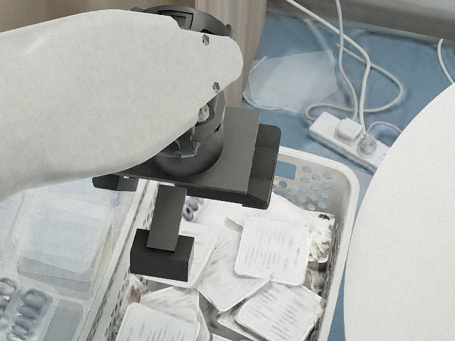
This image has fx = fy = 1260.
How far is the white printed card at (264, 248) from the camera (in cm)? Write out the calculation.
Actual size ~ 6.4 cm
Opposite edges: (239, 244), (308, 257)
Size in the image = sqrt((308 - 239)**2 + (257 - 244)**2) = 70 px
Depth = focal length * actual size / size in the image = 1260 * 6.4 / 70 = 115.2 cm
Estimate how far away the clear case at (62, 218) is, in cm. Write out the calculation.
Actual size ~ 7.4 cm
Opposite edges: (20, 211), (102, 226)
Size in the image = sqrt((102 - 20)**2 + (226 - 211)**2) = 83 px
Depth = focal length * actual size / size in the image = 1260 * 7.4 / 83 = 112.3 cm
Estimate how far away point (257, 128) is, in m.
0.934
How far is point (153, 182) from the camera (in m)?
1.177
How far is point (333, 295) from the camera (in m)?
1.107
